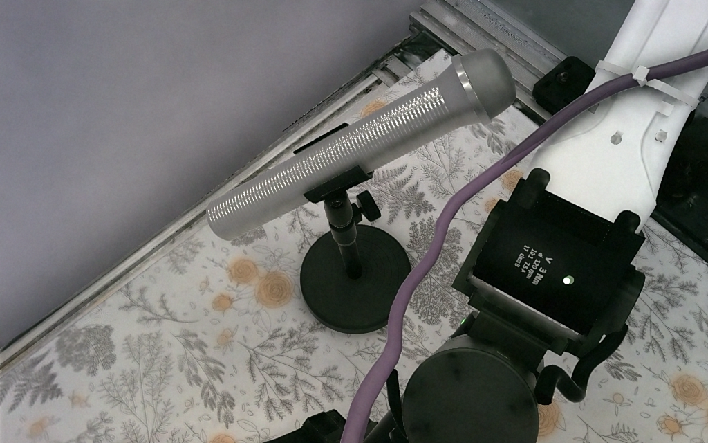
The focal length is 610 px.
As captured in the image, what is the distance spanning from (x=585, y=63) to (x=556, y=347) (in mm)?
521

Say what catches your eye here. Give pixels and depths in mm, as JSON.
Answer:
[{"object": "black round stand", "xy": [359, 295], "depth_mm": 608}]

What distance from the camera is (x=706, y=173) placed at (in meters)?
0.657

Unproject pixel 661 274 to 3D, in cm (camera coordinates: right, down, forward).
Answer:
(30.7, 5.3, 61.4)

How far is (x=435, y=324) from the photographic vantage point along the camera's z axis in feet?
2.002

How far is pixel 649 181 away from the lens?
29.4 centimetres

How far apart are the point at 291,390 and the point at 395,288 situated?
0.141 meters

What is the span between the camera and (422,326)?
61.0 cm

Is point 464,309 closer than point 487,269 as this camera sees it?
No

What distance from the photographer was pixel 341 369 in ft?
1.962

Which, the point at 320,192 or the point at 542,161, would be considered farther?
the point at 320,192

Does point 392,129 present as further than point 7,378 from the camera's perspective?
No

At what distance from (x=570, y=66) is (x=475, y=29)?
0.133 m

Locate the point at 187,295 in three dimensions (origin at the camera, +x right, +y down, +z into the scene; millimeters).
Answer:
(-174, 78, 644)

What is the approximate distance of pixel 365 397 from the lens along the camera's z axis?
0.248 m

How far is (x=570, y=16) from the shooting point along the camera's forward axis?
2.532 feet

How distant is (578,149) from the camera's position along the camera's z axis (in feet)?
0.991
